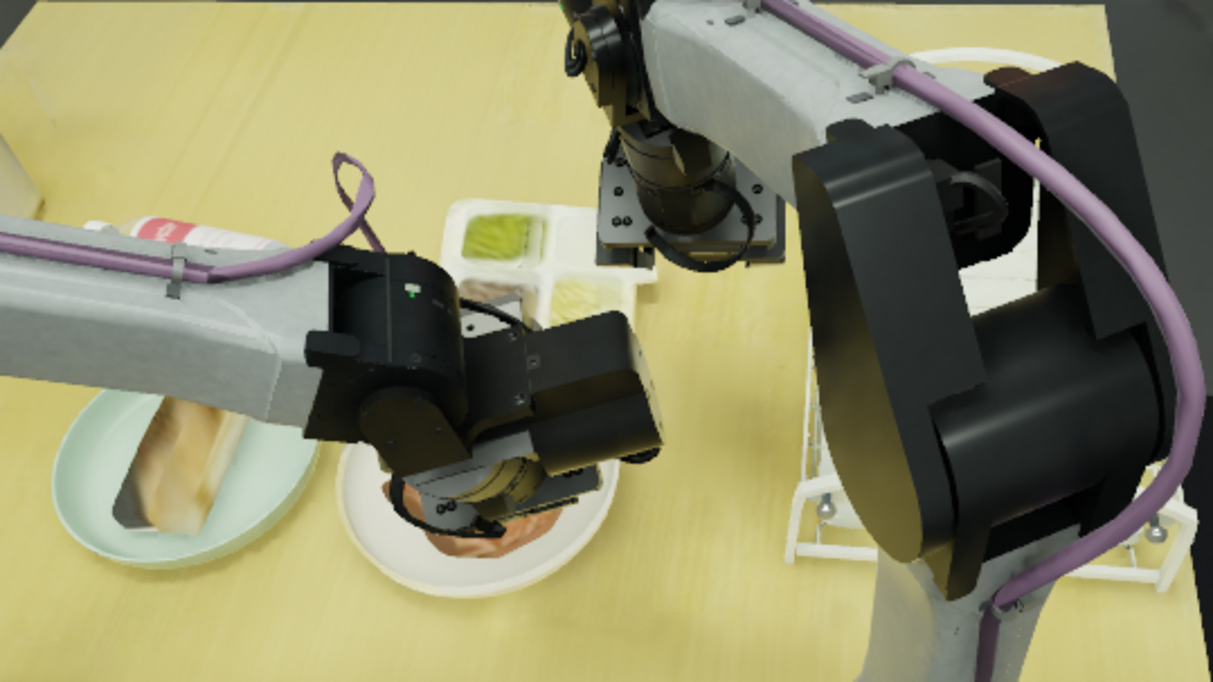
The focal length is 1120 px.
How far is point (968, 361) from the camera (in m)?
0.31
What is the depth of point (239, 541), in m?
0.81
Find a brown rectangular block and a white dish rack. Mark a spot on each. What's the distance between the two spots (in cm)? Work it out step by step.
Brown rectangular block: at (199, 451), depth ≈ 83.6 cm
White dish rack: at (829, 494), depth ≈ 72.5 cm
Gap in the image plane ≈ 45.3 cm
Depth gap = 83.6 - 72.5 = 11.1 cm
Distance = √(gap in the image plane² + depth gap²) = √(45.3² + 11.1²) = 46.6 cm
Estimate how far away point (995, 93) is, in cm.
31.9
